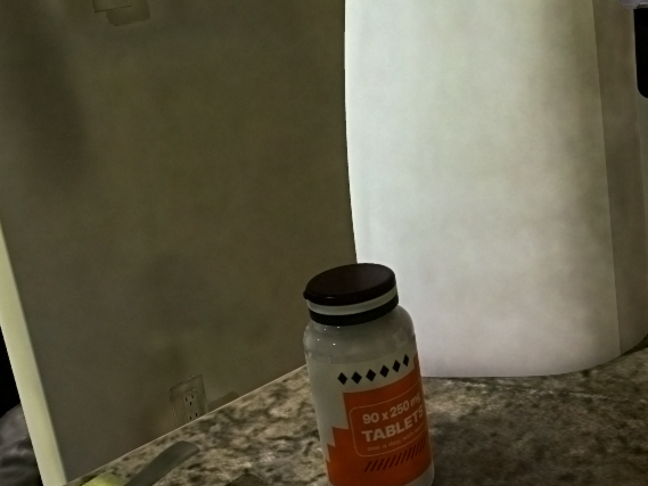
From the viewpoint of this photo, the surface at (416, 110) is 51.3 cm away.
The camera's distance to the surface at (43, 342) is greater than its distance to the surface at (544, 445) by 129.4 cm.
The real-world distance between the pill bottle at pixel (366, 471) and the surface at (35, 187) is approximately 137.7 cm.
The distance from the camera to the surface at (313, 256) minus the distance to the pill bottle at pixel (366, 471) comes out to 164.0 cm.
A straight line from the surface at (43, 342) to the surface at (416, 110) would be 138.3 cm long.
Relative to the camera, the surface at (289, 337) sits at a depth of 208.5 cm.
